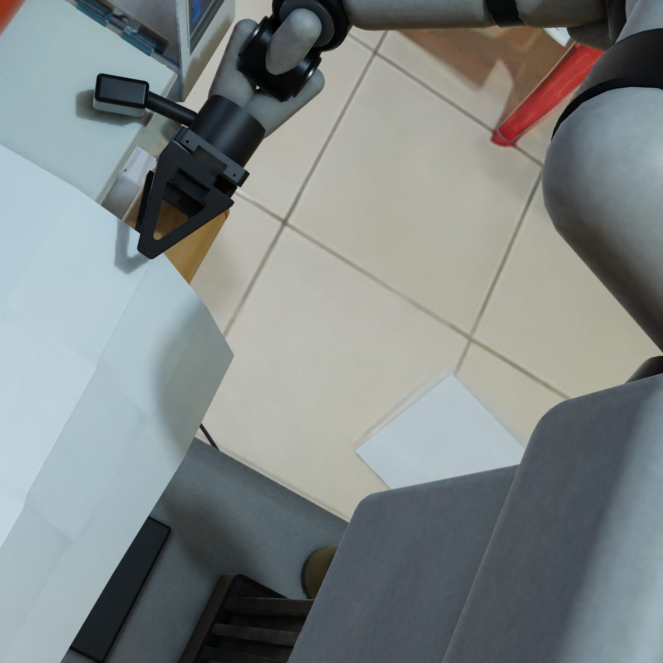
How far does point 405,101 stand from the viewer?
6.695 feet

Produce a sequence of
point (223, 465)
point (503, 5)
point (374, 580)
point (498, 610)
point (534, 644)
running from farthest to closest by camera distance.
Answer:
point (223, 465)
point (503, 5)
point (374, 580)
point (498, 610)
point (534, 644)

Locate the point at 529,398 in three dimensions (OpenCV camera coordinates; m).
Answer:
(0.369, 0.124, 1.998)

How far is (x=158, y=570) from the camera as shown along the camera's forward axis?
147.5cm

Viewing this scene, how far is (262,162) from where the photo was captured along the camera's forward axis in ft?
6.235

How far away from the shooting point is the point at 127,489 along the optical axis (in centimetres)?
92.5

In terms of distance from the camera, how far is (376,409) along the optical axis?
6.158ft

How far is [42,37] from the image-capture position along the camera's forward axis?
2.962ft

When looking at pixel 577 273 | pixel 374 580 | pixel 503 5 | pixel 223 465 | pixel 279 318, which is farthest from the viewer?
pixel 577 273

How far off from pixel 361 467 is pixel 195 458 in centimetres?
40.3

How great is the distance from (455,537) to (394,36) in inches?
63.06

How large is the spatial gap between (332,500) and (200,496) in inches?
13.84

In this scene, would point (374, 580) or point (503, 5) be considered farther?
point (503, 5)

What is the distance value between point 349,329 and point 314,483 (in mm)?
279

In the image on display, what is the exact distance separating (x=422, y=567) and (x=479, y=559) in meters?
0.067

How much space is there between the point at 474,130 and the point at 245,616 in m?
1.118

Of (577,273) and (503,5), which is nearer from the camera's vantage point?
(503,5)

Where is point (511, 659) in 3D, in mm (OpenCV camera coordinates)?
(73, 133, 437)

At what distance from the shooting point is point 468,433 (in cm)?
193.2

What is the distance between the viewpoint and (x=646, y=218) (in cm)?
45.9

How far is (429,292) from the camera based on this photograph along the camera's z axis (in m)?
1.968

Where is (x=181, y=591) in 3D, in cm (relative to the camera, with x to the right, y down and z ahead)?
(-20.7, 35.9, 148.0)

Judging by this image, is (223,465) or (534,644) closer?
(534,644)
